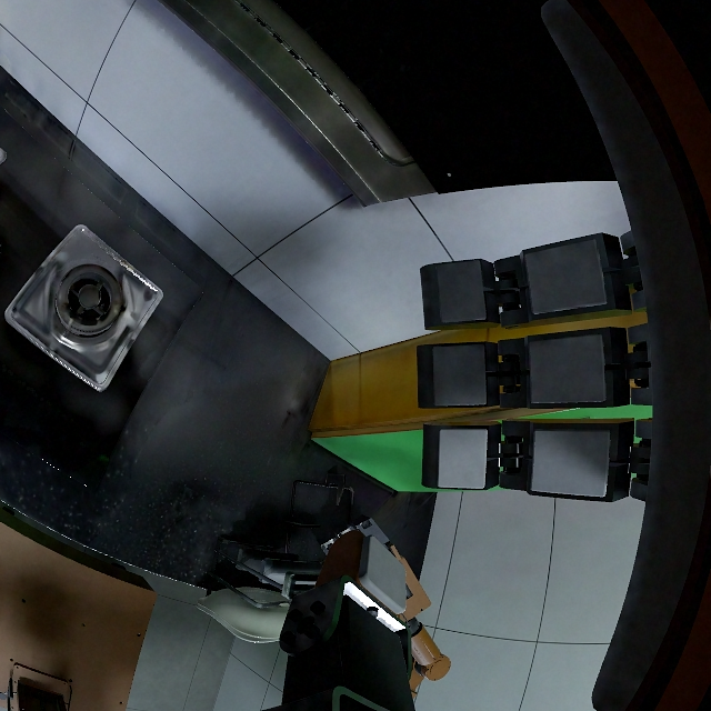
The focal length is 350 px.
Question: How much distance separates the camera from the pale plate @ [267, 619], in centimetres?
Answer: 38

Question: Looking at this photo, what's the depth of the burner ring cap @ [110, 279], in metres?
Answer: 0.43

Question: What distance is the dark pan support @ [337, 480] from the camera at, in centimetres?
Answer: 71

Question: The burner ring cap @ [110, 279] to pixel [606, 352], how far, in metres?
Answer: 0.57

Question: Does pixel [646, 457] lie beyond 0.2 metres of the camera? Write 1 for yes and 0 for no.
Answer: 0

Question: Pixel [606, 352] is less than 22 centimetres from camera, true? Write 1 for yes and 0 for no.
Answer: 1

